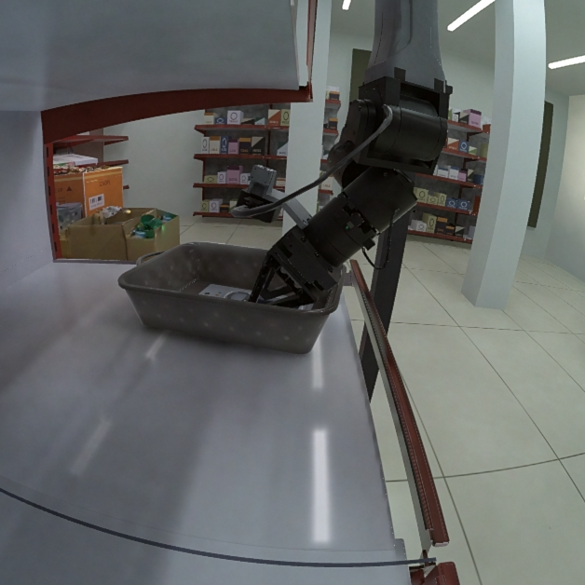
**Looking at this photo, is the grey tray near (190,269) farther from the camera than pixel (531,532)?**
no

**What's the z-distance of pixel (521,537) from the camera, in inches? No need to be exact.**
The camera is 30 inches from pixel (521,537).

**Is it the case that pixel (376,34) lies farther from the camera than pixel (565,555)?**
no

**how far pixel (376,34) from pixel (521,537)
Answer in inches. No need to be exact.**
Roughly 52 inches in a straight line.

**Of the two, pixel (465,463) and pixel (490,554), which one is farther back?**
Farther: pixel (465,463)

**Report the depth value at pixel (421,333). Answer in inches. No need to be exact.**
Estimated at 80 inches.

